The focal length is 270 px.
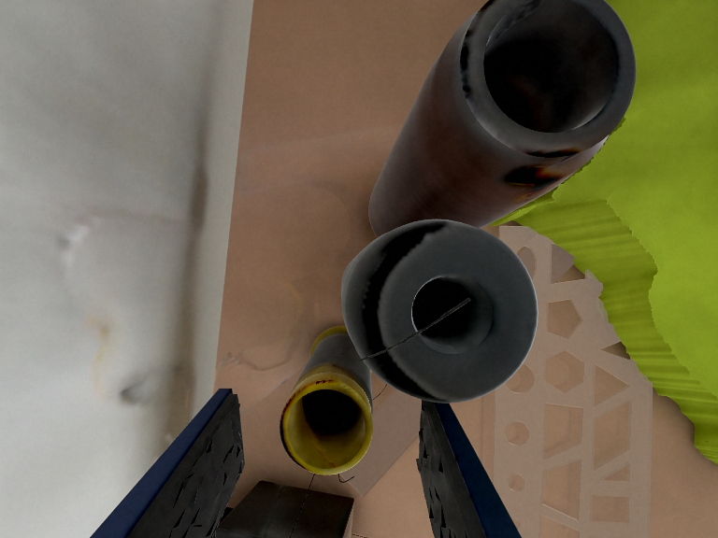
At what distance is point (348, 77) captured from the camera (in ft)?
0.541

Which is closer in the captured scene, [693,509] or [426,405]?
[426,405]

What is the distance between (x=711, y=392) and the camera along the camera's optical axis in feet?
0.455

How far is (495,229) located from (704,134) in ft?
0.285

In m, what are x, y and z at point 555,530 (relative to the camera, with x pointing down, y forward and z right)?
(0.152, 0.158, 0.115)

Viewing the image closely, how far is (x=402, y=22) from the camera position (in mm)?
166

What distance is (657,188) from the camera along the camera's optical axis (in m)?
0.122

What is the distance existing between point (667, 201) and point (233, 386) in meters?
0.239

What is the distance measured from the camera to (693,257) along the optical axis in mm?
129

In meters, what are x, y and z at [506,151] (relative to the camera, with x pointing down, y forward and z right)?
(-0.021, 0.049, 0.026)

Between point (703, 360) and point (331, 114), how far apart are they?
24.0 centimetres

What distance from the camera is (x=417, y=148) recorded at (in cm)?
6.5

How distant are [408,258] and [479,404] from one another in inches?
6.14

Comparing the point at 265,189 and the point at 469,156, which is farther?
the point at 265,189

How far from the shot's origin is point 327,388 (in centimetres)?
8.1

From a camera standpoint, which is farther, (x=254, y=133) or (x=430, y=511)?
(x=254, y=133)

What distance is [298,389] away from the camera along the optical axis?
3.20 inches
